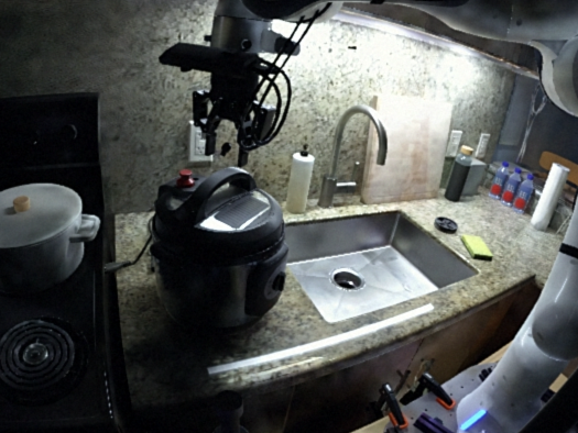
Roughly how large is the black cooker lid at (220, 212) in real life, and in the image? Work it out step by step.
Real span ≈ 21.5 cm
Endpoints: (156, 212), (282, 212)
Span in pixels = 282 − 156 = 126 px
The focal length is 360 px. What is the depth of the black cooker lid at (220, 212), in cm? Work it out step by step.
Distance = focal length × real span ÷ span in pixels = 360 × 21.5 ÷ 126 = 61.4 cm
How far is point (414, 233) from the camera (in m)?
1.19
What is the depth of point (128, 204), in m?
0.91
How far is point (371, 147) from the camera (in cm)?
114.9
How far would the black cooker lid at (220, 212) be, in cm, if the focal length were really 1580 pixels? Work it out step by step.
Distance = focal length × real span ÷ span in pixels = 1580 × 21.5 ÷ 126 = 269.6 cm
